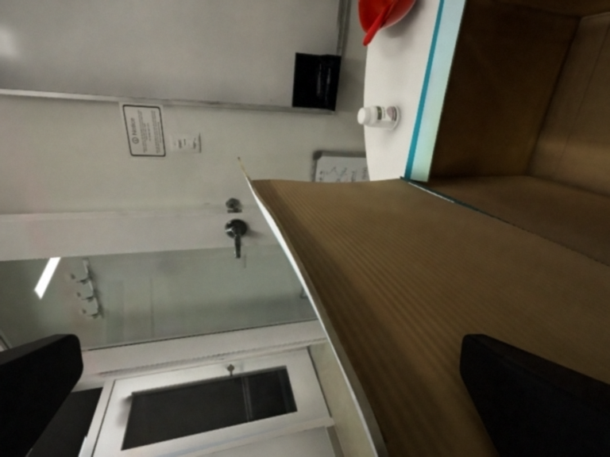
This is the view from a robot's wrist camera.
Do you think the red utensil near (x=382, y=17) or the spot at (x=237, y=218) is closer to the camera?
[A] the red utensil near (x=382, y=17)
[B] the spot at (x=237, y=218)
A

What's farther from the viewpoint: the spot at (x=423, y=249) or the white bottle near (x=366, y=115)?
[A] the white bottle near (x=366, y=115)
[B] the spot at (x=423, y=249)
A

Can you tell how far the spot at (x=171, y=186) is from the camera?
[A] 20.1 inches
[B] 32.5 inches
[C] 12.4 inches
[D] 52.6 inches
D

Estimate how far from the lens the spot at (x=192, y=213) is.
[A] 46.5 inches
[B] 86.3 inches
A

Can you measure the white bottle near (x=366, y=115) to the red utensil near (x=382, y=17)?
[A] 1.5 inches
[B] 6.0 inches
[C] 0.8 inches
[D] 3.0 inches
B

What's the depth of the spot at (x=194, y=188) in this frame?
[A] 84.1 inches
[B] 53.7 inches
B

